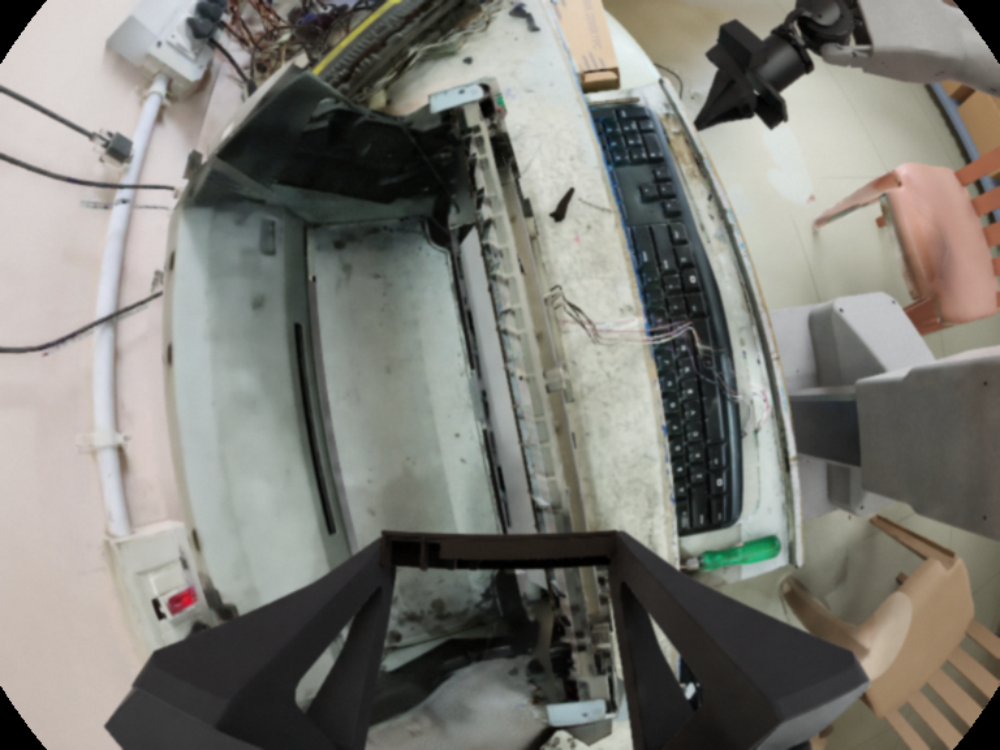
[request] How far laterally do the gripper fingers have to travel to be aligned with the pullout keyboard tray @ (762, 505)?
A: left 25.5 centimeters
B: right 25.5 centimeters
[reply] B: right 25.5 centimeters
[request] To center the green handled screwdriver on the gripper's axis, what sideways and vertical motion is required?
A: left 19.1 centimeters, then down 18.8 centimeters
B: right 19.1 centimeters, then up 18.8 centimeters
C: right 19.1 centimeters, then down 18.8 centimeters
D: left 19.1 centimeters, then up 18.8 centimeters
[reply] C: right 19.1 centimeters, then down 18.8 centimeters
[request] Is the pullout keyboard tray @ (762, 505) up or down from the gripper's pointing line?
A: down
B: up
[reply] A: down
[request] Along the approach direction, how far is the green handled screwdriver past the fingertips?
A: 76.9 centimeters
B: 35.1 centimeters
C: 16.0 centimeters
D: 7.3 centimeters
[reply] C: 16.0 centimeters
